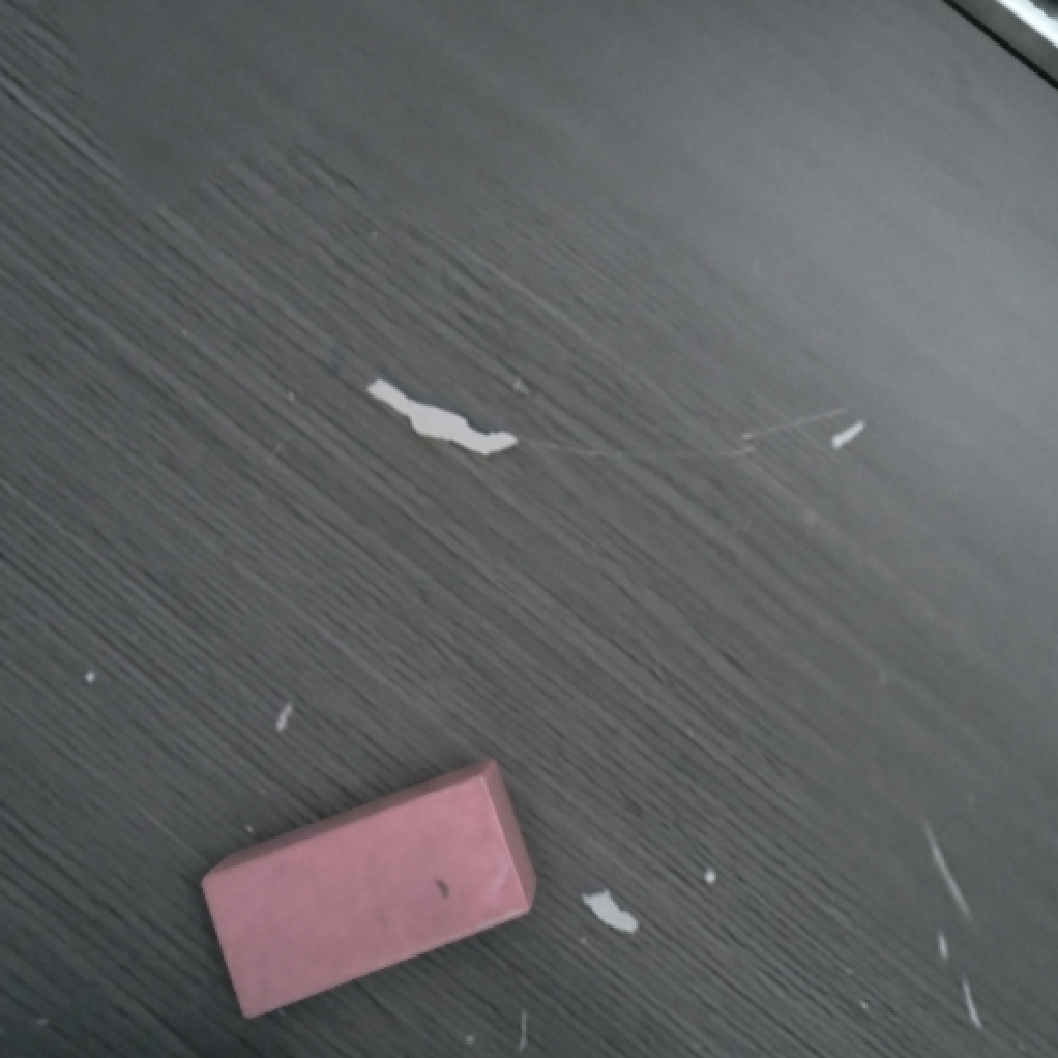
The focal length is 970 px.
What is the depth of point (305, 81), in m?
0.221
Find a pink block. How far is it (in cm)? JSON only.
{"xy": [340, 912], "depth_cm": 19.2}
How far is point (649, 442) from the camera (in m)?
0.216
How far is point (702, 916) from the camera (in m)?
0.208
